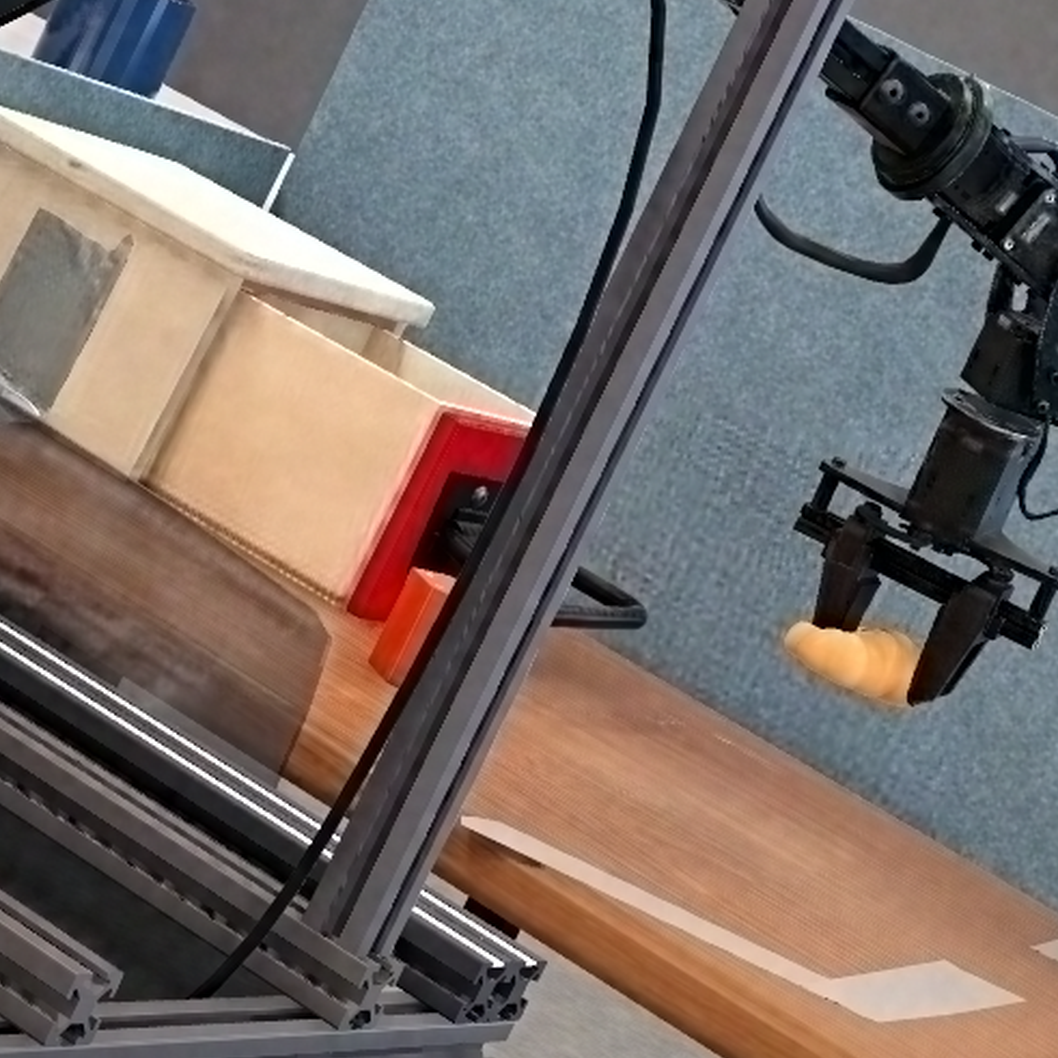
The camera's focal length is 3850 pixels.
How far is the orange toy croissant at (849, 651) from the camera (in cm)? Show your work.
True size ≈ 4.8 cm
Edges: (788, 629), (913, 675)
Size in pixels = √((913 − 788)² + (675 − 629)²) = 133 px
Depth = focal length × true size / size in pixels = 3850 × 4.8 / 133 = 138.9 cm
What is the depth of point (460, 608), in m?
1.022
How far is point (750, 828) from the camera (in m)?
1.438
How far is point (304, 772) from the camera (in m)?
1.261
